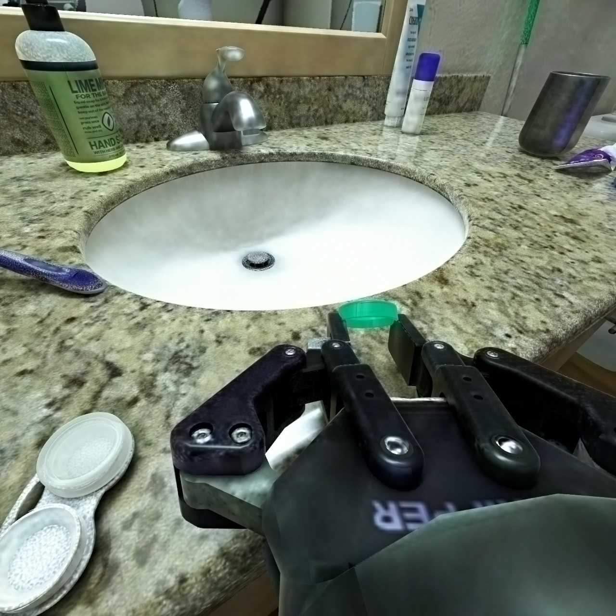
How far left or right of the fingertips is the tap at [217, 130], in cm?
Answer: left 15.8 centimeters
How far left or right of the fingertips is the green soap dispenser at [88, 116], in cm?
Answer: left 26.7 centimeters
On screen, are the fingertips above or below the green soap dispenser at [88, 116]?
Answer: below
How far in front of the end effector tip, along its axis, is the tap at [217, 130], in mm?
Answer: 357 millimeters
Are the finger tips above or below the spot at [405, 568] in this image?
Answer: above
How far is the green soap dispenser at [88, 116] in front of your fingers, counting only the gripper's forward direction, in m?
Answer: 0.238 meters
